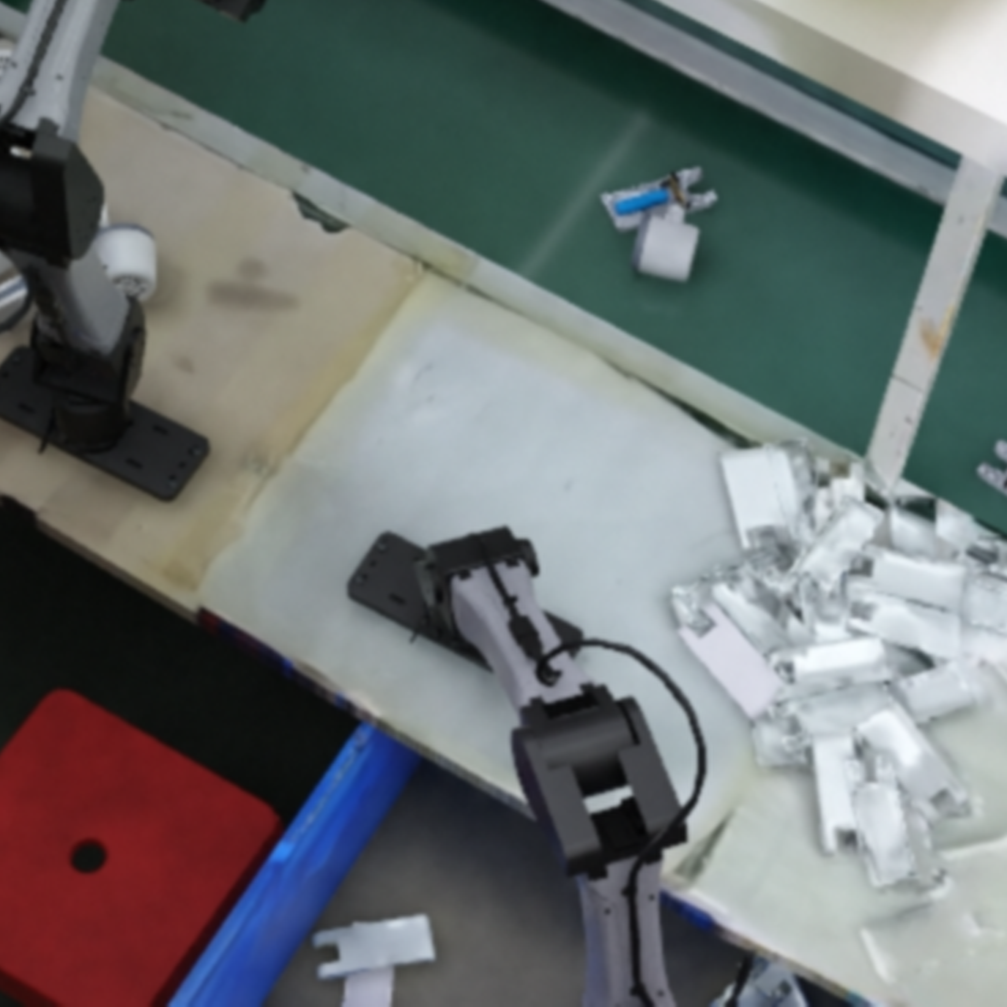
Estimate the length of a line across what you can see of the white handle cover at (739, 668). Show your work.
True size ≈ 8.4 cm
Edge pixels: (707, 632), (772, 705)
Size in pixels = √((772 − 707)² + (705 − 632)²) = 98 px
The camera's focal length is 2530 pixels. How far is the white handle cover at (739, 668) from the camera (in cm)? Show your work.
Distance from the camera = focal length × true size ÷ size in pixels = 2530 × 8.4 ÷ 98 = 216.9 cm
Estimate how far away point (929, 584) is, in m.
2.204
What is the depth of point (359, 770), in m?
2.166
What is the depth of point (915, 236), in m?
2.459
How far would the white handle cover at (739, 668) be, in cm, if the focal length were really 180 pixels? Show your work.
Distance from the camera = focal length × true size ÷ size in pixels = 180 × 8.4 ÷ 98 = 15.4 cm
